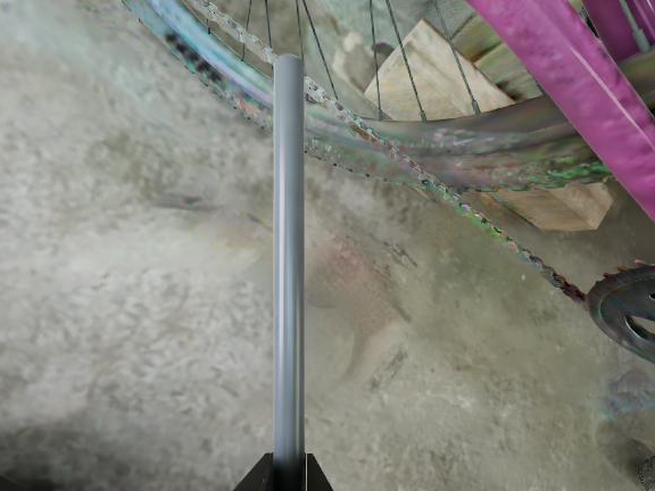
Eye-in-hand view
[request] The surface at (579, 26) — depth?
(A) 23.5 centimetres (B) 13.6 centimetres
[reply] (B)
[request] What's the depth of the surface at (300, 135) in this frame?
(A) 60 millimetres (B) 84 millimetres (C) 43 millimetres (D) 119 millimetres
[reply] (A)
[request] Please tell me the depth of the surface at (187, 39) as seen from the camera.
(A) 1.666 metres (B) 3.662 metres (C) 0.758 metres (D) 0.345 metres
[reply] (D)
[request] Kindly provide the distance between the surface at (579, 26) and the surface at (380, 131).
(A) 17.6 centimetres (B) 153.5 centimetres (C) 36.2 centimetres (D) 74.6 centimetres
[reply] (A)
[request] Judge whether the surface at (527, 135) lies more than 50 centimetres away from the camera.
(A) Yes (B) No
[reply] (B)
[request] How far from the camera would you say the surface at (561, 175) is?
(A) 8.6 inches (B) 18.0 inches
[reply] (A)
